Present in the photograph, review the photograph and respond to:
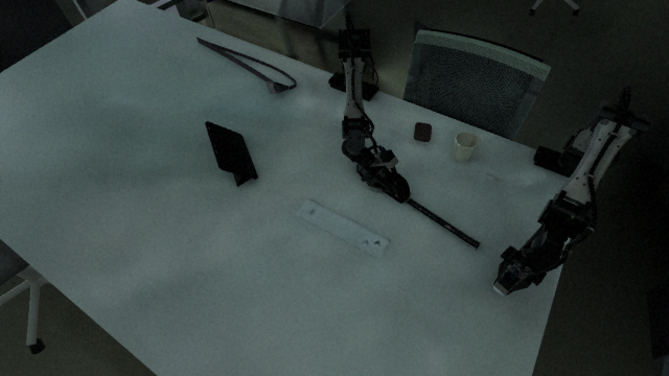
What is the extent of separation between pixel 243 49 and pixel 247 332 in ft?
4.072

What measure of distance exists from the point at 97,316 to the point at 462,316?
3.157ft

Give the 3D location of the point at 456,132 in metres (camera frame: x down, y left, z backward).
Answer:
(-0.200, -0.436, -1.316)

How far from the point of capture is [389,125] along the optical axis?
4.418ft

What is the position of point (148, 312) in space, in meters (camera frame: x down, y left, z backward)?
(0.334, 0.496, -0.982)

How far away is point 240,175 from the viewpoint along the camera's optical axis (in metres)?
1.186

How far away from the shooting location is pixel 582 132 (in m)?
1.036

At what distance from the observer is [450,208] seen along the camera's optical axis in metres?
1.133

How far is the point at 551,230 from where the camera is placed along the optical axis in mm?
804

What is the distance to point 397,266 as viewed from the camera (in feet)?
3.377

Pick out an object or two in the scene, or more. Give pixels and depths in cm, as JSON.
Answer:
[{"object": "white paper cup", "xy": [470, 141], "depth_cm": 122.2}, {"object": "white flat strip", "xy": [348, 228], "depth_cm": 110.4}, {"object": "black tape measure", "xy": [391, 180], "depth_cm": 110.0}, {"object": "black tablet", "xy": [224, 150], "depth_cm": 118.5}]

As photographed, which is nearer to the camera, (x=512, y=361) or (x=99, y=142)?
(x=512, y=361)

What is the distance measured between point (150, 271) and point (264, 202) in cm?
38.2

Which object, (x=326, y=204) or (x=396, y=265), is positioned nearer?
(x=396, y=265)

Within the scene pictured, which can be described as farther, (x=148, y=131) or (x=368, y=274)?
(x=148, y=131)

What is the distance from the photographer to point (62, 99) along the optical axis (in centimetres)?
150.5

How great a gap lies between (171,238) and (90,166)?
1.533 ft

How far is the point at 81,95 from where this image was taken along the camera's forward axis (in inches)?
59.68
